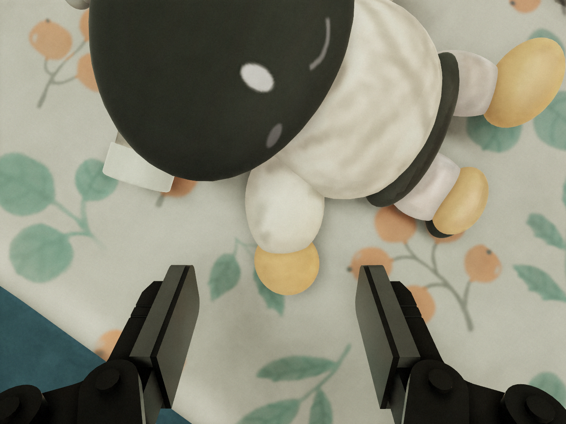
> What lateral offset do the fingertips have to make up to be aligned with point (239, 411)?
left by 0.021 m
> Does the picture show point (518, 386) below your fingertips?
yes
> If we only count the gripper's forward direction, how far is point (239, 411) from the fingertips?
approximately 0.018 m
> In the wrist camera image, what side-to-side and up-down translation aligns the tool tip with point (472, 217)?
right by 0.079 m / up by 0.009 m
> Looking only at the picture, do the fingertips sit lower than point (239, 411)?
no
